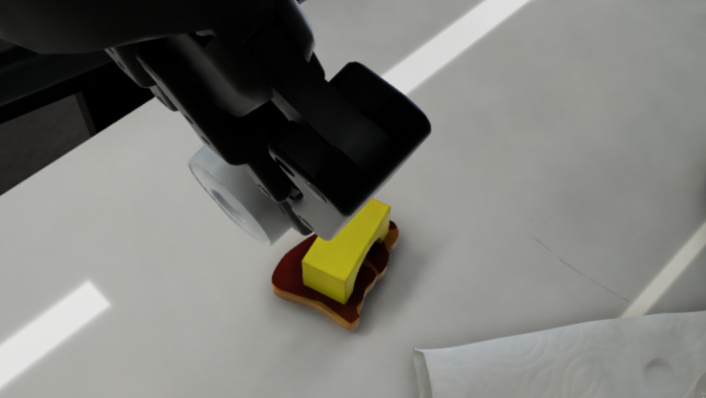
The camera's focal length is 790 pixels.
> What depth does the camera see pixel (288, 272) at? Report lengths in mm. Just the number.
493
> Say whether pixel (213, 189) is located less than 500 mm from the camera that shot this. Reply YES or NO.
YES.
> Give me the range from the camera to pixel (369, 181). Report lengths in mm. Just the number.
158
